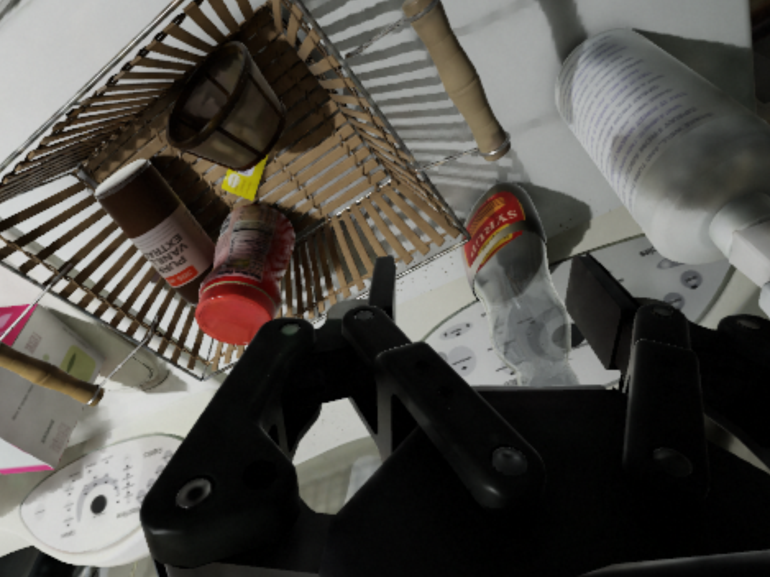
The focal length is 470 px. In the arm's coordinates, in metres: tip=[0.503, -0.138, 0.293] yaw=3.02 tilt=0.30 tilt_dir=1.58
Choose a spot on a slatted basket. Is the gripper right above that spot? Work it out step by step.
Slatted basket: pixel (495, 147)
Going straight down, the gripper lands at: (417, 42)
Error right in the picture ≈ 0.038 m
Error up in the picture ≈ -0.024 m
Picture right, in the arm's axes = (cos(yaw), sin(yaw)) = (cos(3.02), sin(3.02)) = (-0.993, 0.121)
Picture up, in the arm's axes = (-sin(yaw), cos(yaw)) = (-0.121, -0.993)
Move = error right × picture right + error up × picture up = 0.038 × (-0.993, 0.121) + (-0.024) × (-0.121, -0.993) = (-0.035, 0.028) m
Target = tip + move = (0.503, -0.138) + (-0.035, 0.028) = (0.468, -0.110) m
Length of the move = √((-0.035)² + 0.028²) = 0.045 m
Lined up (within 0.02 m)? 0.045 ≥ 0.02, so no
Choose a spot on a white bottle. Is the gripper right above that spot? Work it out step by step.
White bottle: pixel (634, 129)
Going straight down, the gripper lands at: (417, 42)
Error right in the picture ≈ 0.122 m
Error up in the picture ≈ -0.010 m
Picture right, in the arm's axes = (cos(yaw), sin(yaw)) = (cos(3.02), sin(3.02)) = (-0.993, 0.121)
Picture up, in the arm's axes = (-sin(yaw), cos(yaw)) = (-0.121, -0.993)
Move = error right × picture right + error up × picture up = 0.122 × (-0.993, 0.121) + (-0.010) × (-0.121, -0.993) = (-0.120, 0.025) m
Target = tip + move = (0.503, -0.138) + (-0.120, 0.025) = (0.383, -0.113) m
Length of the move = √((-0.120)² + 0.025²) = 0.123 m
Lined up (within 0.02 m)? 0.123 ≥ 0.02, so no
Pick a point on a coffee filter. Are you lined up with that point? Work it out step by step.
Coffee filter: pixel (250, 125)
Going straight down, the gripper lands at: (417, 42)
Error right in the picture ≈ -0.128 m
Error up in the picture ≈ -0.034 m
Picture right, in the arm's axes = (cos(yaw), sin(yaw)) = (cos(3.02), sin(3.02)) = (-0.993, 0.121)
Picture up, in the arm's axes = (-sin(yaw), cos(yaw)) = (-0.121, -0.993)
Move = error right × picture right + error up × picture up = -0.128 × (-0.993, 0.121) + (-0.034) × (-0.121, -0.993) = (0.131, 0.018) m
Target = tip + move = (0.503, -0.138) + (0.131, 0.018) = (0.634, -0.120) m
Length of the move = √(0.131² + 0.018²) = 0.132 m
Lined up (within 0.02 m)? 0.132 ≥ 0.02, so no
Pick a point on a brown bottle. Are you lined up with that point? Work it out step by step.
Brown bottle: pixel (168, 229)
Going straight down, the gripper lands at: (417, 42)
Error right in the picture ≈ -0.223 m
Error up in the picture ≈ -0.135 m
Picture right, in the arm's axes = (cos(yaw), sin(yaw)) = (cos(3.02), sin(3.02)) = (-0.993, 0.121)
Picture up, in the arm's axes = (-sin(yaw), cos(yaw)) = (-0.121, -0.993)
Move = error right × picture right + error up × picture up = -0.223 × (-0.993, 0.121) + (-0.135) × (-0.121, -0.993) = (0.238, 0.107) m
Target = tip + move = (0.503, -0.138) + (0.238, 0.107) = (0.741, -0.031) m
Length of the move = √(0.238² + 0.107²) = 0.261 m
Lined up (within 0.02 m)? 0.261 ≥ 0.02, so no
